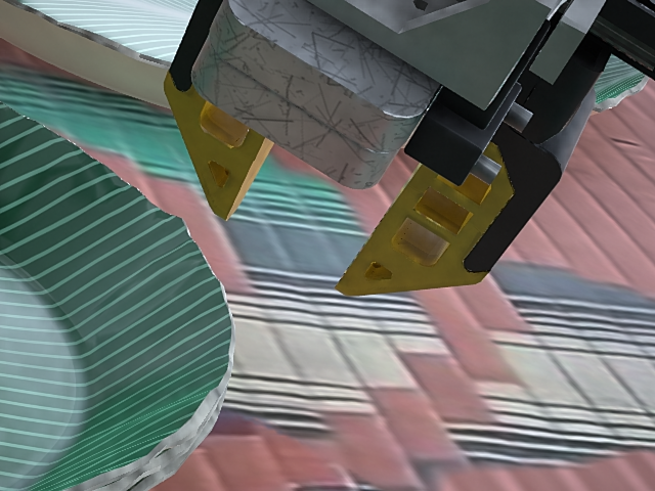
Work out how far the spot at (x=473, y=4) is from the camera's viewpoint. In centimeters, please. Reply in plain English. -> I'd estimate 45.9 centimeters.
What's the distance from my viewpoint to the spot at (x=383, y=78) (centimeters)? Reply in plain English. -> 47.2 centimeters or so.
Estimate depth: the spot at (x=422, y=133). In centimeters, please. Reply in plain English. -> Around 48.1 centimeters.
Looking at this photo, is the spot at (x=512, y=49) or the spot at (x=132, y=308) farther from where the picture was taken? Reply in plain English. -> The more distant is the spot at (x=132, y=308).
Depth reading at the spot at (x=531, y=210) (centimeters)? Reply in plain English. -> Estimated at 54.4 centimeters.
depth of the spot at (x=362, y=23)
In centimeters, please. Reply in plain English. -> It's 47.1 centimeters away.
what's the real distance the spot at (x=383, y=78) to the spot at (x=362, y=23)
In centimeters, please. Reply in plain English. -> It's about 1.1 centimeters.
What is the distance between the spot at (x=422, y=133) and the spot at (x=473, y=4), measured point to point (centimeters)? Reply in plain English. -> Looks like 3.2 centimeters.
